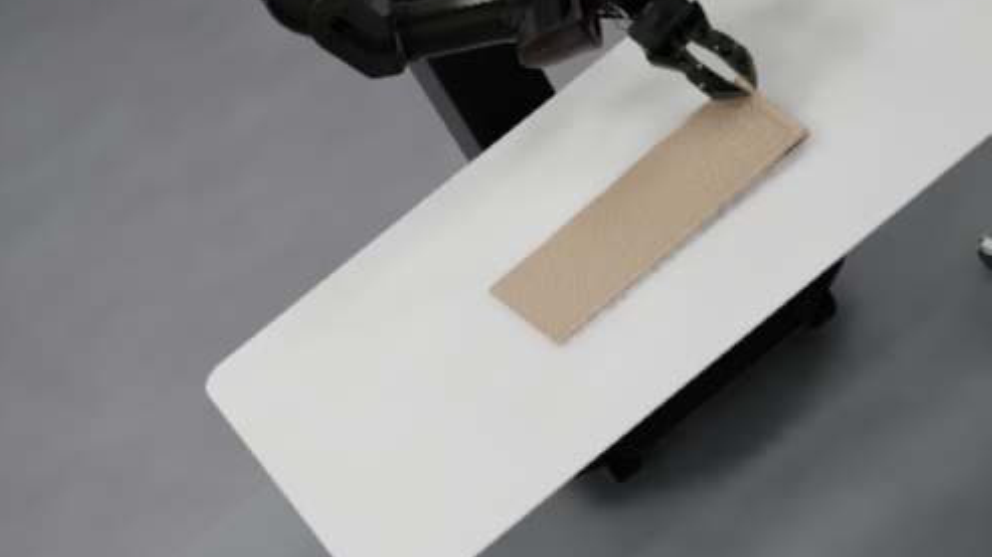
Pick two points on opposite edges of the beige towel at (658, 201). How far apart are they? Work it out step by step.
Actual size ≈ 39.0 cm
Edges: (523, 317), (774, 103)
Size in the image = √((774 - 523)² + (317 - 103)²) = 330 px
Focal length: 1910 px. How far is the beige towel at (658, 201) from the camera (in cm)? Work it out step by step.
Depth = focal length × actual size / size in the image = 1910 × 39.0 / 330 = 225.7 cm
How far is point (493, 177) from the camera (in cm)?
248.5
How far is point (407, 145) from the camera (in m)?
4.099
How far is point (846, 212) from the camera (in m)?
2.108
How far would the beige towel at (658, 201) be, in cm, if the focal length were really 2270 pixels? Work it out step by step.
Depth = focal length × actual size / size in the image = 2270 × 39.0 / 330 = 268.3 cm
